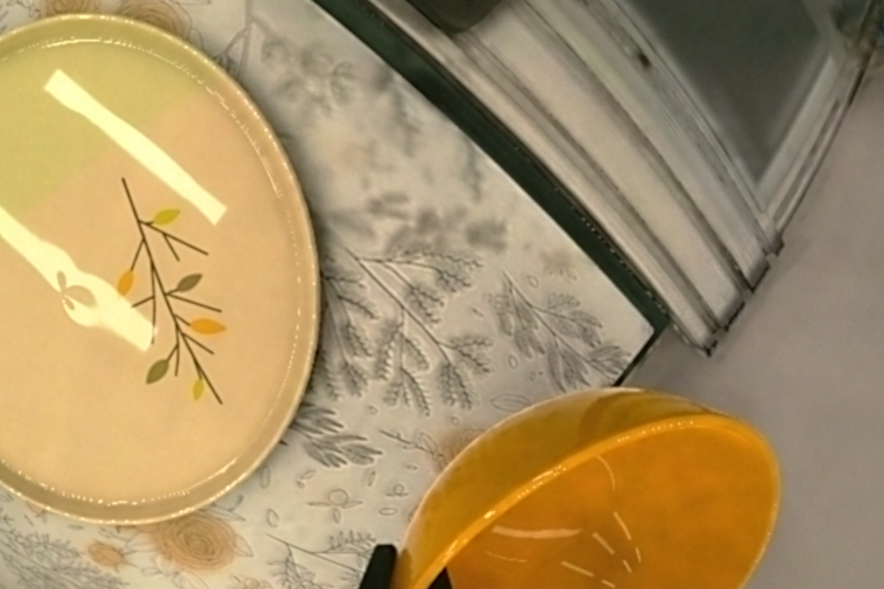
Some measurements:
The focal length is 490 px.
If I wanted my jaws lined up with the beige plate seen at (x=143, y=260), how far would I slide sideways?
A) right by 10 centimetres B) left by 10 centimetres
B
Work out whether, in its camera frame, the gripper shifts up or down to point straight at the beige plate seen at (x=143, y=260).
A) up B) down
A
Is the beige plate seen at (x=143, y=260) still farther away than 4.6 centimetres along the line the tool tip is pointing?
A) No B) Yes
B
